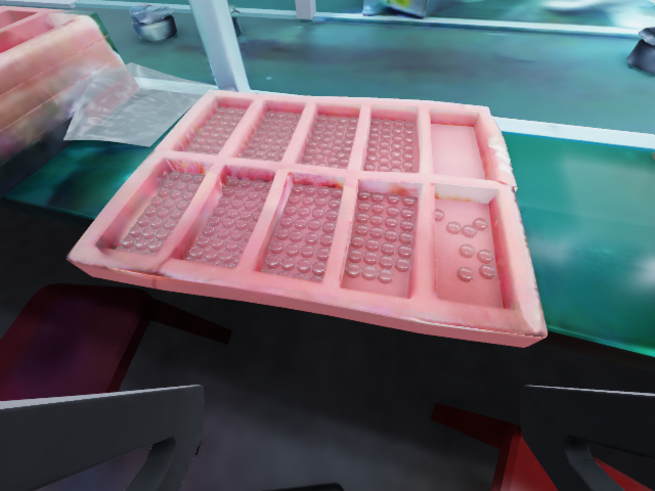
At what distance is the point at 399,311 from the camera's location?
222 mm

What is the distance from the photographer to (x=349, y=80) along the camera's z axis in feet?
1.669

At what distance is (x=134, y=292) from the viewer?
2.100 ft

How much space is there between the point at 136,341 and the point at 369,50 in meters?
0.784

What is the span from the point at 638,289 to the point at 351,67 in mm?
531

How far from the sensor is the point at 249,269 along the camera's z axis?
248 mm

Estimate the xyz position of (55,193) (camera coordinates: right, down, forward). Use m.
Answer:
(-0.342, -0.065, 0.353)

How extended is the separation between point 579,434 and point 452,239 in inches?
9.45

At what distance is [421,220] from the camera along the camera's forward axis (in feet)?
0.885

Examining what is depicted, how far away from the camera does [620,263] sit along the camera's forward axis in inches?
10.62

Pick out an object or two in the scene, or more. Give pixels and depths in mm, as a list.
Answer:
- pink plastic tray [270,217]: 286 mm

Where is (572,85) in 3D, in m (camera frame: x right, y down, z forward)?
(0.412, -0.269, 0.472)

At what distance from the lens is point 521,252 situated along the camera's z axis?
0.811ft

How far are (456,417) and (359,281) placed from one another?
0.655 metres

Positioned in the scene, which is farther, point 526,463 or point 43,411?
point 526,463

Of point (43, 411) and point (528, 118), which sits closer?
point (43, 411)

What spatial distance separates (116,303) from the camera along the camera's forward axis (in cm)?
62.6

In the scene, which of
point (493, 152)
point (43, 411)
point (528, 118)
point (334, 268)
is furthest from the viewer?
point (528, 118)
